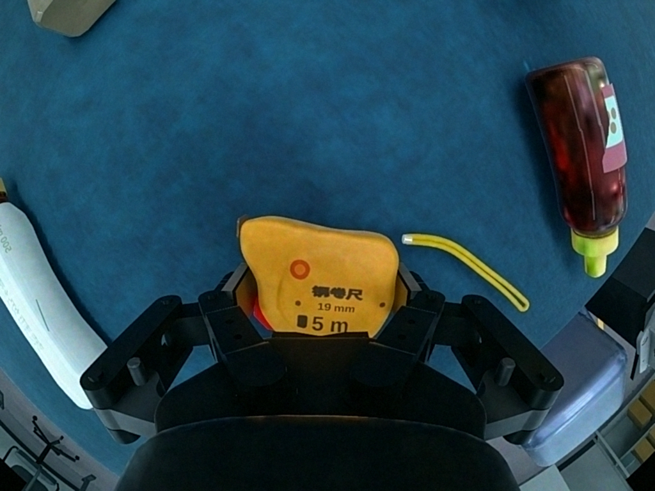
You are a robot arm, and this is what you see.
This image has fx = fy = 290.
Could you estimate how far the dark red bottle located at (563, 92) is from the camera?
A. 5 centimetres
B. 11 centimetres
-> B
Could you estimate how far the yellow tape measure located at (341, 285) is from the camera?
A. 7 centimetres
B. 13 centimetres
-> B
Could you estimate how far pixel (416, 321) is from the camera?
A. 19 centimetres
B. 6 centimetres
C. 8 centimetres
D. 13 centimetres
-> C
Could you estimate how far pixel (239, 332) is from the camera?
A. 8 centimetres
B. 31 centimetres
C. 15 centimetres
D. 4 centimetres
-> A
